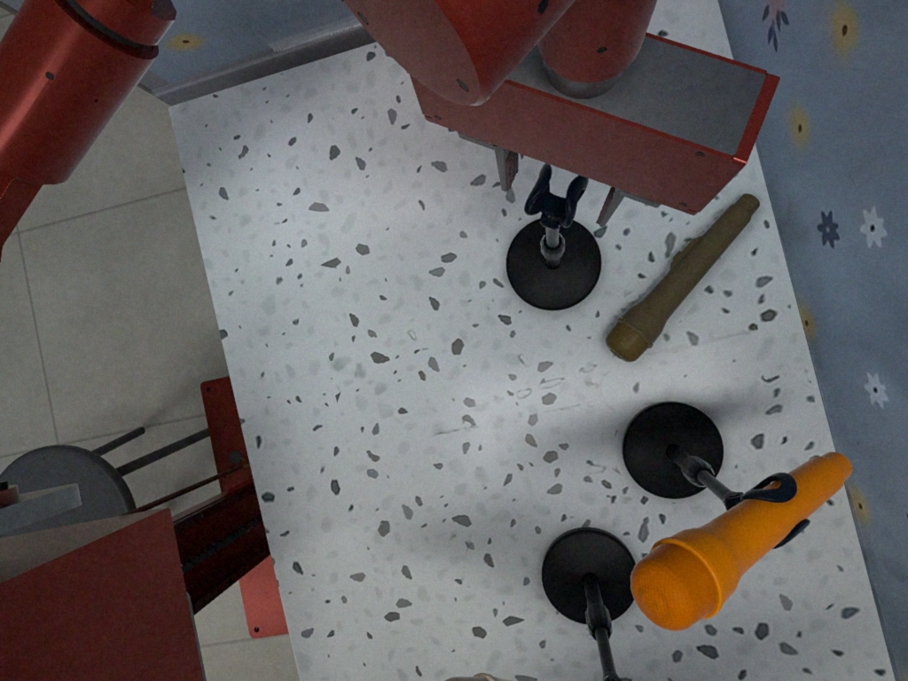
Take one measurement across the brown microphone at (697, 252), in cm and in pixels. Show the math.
Actual span ≈ 23.3 cm
Opposite edges: (616, 356), (741, 196)
Apparent span = √((741 - 616)² + (356 - 196)²) = 203 px
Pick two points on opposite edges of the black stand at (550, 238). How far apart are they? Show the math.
Actual span ≈ 9.9 cm
Opposite edges: (522, 228), (601, 257)
Apparent span = √((601 - 522)² + (257 - 228)²) = 84 px
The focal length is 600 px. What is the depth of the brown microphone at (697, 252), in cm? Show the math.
Depth = focal length · actual span / apparent span = 600 · 23.3 / 203 = 68.9 cm
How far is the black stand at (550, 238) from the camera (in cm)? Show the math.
Depth = focal length · actual span / apparent span = 600 · 9.9 / 84 = 70.7 cm
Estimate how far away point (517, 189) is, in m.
0.740
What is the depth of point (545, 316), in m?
0.736
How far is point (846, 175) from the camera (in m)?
0.545
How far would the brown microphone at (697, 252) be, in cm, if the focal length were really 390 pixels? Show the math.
Depth = focal length · actual span / apparent span = 390 · 23.3 / 203 = 44.8 cm
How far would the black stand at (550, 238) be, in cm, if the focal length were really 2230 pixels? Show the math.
Depth = focal length · actual span / apparent span = 2230 · 9.9 / 84 = 262.8 cm
